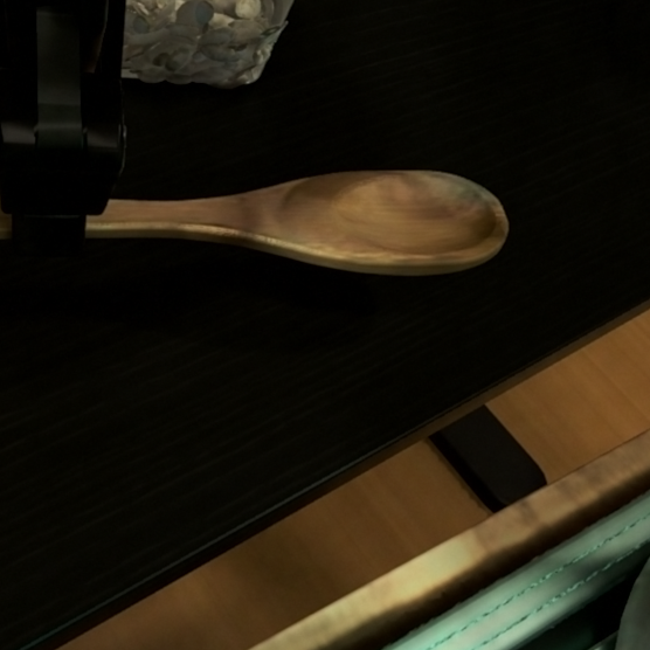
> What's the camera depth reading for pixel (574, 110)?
50.2 cm.
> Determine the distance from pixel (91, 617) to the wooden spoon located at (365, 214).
16.1 cm.
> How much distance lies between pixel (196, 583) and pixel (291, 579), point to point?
10.3 cm.
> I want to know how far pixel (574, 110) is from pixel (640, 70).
6.3 cm.
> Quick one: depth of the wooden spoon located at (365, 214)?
34.9 cm.
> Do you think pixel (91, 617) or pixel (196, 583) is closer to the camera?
Pixel (91, 617).
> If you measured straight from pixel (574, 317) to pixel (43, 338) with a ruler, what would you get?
21.3 cm.
